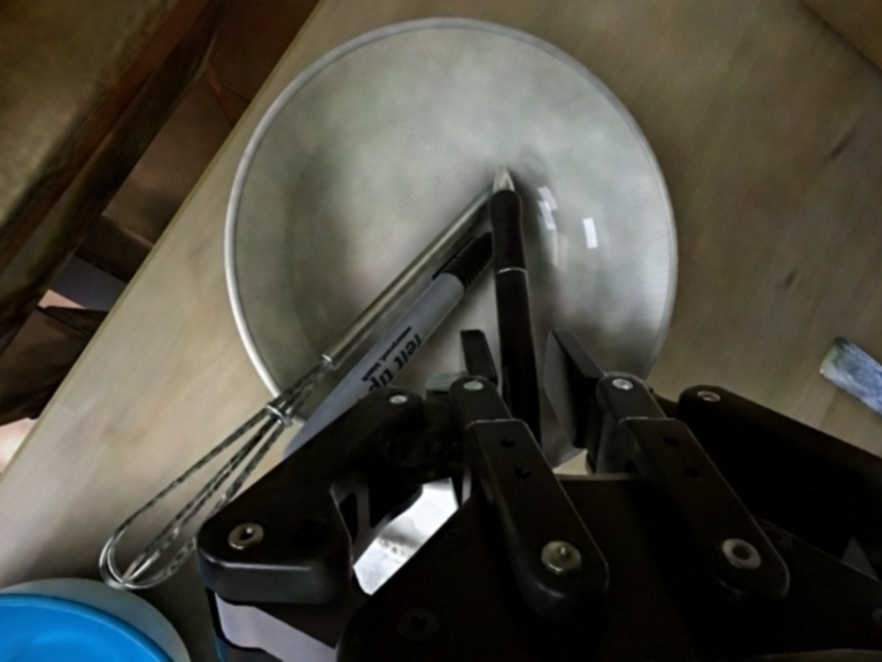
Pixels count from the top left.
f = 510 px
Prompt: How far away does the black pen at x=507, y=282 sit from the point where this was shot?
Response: 0.170 m

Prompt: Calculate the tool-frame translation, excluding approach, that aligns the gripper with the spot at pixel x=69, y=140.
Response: 0.184 m left and 0.066 m up

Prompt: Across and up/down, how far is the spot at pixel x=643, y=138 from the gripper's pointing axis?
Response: 0.041 m right and 0.068 m up

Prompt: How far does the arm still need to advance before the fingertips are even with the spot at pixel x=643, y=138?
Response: 0.022 m

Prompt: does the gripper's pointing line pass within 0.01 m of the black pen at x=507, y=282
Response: Nope

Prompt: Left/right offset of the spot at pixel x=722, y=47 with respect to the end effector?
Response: 0.108 m right

